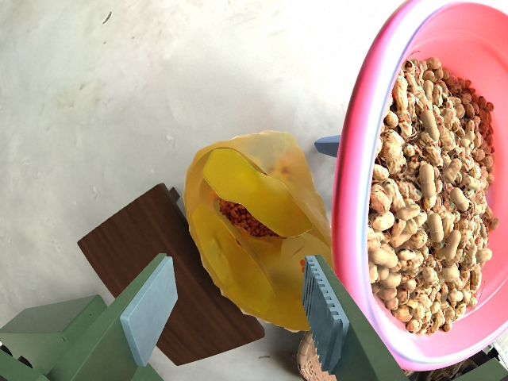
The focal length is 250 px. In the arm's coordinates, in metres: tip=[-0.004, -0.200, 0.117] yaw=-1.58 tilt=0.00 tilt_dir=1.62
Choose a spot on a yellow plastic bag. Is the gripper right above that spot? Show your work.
Yellow plastic bag: pixel (280, 275)
Where the gripper would land: (249, 193)
Error right in the picture ~ 0.056 m
Error up in the picture ~ -0.182 m
Picture right, in the arm's axes = (cos(yaw), sin(yaw)) = (cos(-1.58), sin(-1.58)) = (-0.009, -1.000)
Picture up, in the arm's axes = (-sin(yaw), cos(yaw)) = (1.000, -0.009)
Move = error right * picture right + error up * picture up = 0.056 * (-0.009, -1.000) + (-0.182) * (1.000, -0.009) = (-0.183, -0.054) m
Goal = tip + move = (-0.004, -0.200) + (-0.183, -0.054) = (-0.187, -0.254) m
Length of the move = sqrt((-0.183)**2 + (-0.054)**2) = 0.191 m
Lined up (within 0.02 m)? 0.191 >= 0.02, so no
